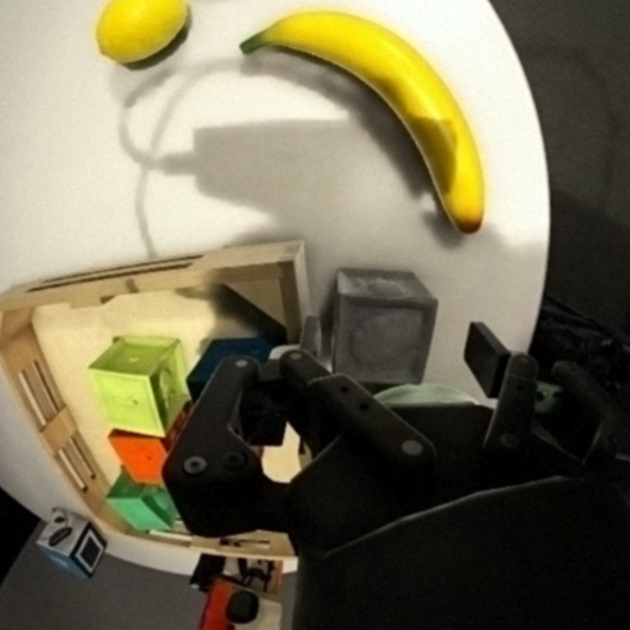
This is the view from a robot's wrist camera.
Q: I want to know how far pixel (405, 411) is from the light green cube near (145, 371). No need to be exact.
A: 0.18 m.
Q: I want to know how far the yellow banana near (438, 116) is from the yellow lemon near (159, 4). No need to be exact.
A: 0.17 m.
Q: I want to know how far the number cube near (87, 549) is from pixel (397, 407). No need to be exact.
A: 0.58 m.
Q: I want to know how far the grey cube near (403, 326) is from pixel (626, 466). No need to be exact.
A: 0.13 m.
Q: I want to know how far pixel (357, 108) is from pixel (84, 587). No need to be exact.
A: 1.31 m.
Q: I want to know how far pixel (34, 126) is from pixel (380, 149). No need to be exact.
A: 0.28 m.
